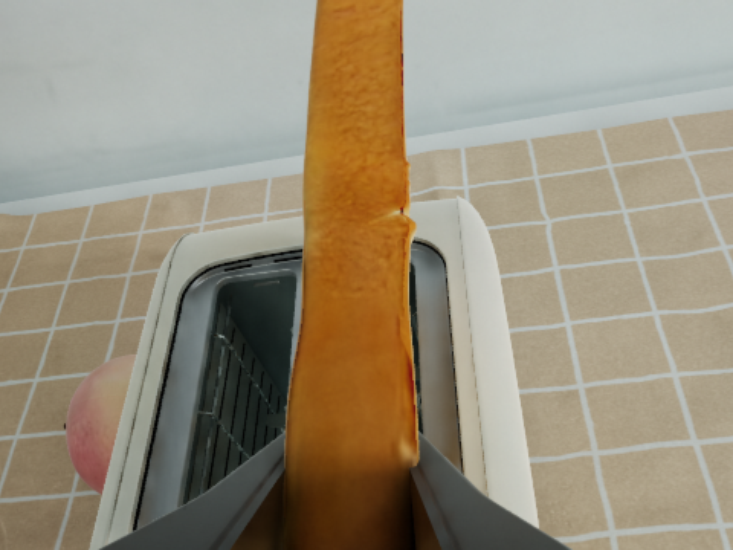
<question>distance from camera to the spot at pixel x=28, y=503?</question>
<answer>approximately 15.3 in</answer>
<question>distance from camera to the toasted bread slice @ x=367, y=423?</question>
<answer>approximately 3.3 in</answer>
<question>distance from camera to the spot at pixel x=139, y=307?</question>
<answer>approximately 18.1 in</answer>
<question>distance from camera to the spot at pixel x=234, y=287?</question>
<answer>approximately 10.0 in</answer>
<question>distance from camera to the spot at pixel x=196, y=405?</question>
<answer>approximately 8.5 in</answer>
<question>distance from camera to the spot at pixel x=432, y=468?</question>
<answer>approximately 3.2 in</answer>
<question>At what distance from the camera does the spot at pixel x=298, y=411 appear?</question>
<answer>approximately 3.4 in</answer>
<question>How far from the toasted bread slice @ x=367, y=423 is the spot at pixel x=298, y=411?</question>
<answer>approximately 0.3 in</answer>
